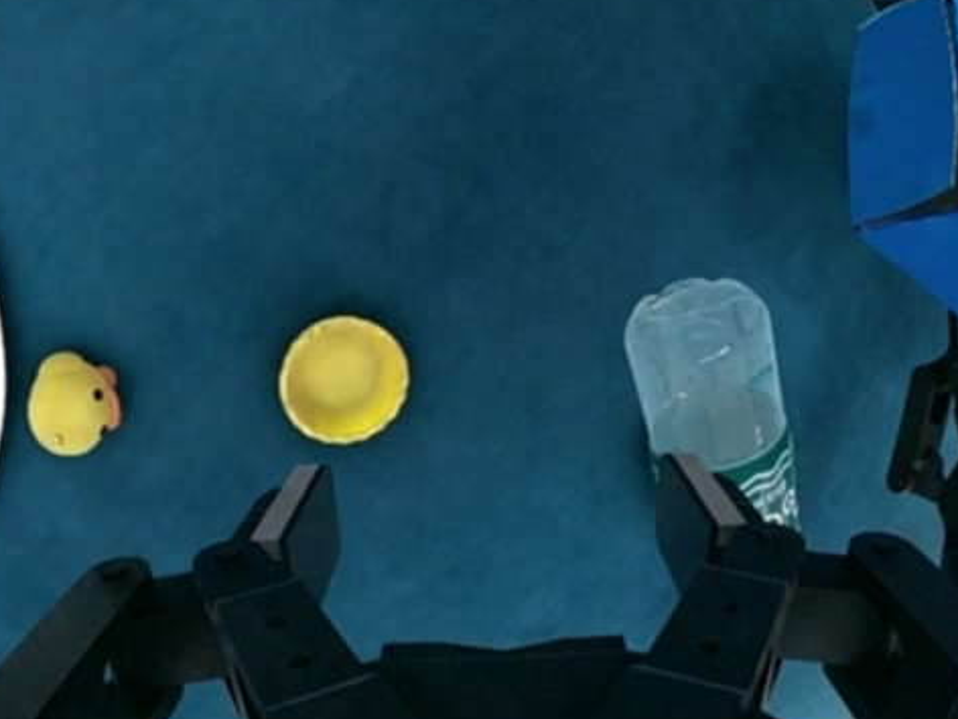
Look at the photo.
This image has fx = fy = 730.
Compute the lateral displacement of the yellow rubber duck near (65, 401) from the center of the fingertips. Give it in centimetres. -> 14.0 cm left
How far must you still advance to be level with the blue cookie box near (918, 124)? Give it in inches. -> 3.1 in
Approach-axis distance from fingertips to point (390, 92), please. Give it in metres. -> 0.124 m
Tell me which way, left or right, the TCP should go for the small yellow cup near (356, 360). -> left
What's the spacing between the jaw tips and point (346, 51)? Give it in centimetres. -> 17.1 cm
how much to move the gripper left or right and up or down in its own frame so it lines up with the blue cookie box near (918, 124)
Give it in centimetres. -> 14.1 cm right, 9.5 cm up
